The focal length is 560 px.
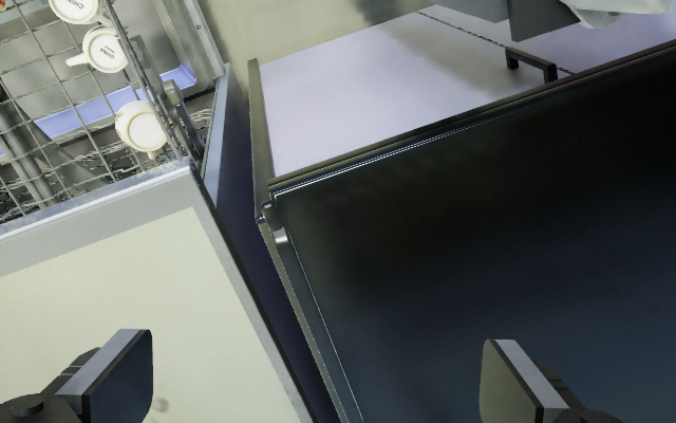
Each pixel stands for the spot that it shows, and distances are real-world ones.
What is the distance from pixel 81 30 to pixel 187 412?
792mm

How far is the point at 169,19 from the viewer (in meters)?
1.081

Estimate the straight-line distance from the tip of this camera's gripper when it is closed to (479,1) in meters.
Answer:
0.338

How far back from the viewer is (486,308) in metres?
0.649

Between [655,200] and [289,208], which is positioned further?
[655,200]

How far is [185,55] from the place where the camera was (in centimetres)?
111.4

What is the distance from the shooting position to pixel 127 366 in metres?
0.127

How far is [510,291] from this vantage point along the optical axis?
644mm

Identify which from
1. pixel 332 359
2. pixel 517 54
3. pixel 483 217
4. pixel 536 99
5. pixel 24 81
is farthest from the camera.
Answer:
pixel 24 81

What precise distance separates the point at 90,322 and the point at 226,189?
0.209 m

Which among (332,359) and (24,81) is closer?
(332,359)

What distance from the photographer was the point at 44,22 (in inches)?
42.05

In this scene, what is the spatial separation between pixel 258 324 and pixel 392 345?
0.157 meters

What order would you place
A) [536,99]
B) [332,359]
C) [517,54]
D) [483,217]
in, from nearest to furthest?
[536,99] → [483,217] → [332,359] → [517,54]

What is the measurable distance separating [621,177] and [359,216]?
0.285 metres

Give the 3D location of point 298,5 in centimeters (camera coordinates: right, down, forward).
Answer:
(-9.0, -46.5, 127.8)

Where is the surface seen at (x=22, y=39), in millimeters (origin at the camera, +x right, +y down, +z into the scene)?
(-601, -327, 1076)

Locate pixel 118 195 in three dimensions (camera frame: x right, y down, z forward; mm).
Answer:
(-207, -15, 534)

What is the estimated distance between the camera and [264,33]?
129.2 centimetres

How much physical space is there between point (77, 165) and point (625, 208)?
77.3cm

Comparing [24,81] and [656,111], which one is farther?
[24,81]

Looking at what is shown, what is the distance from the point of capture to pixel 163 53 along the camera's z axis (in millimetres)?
1125

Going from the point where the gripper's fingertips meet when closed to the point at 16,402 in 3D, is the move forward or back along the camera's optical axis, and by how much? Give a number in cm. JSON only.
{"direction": "back", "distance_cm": 5.3}

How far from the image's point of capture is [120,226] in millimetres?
546

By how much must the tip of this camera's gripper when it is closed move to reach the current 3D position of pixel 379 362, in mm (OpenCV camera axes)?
(54, 136, 507)

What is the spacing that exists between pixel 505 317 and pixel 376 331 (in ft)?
0.505

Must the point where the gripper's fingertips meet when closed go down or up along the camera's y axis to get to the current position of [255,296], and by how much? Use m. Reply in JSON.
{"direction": "down", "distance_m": 0.053}
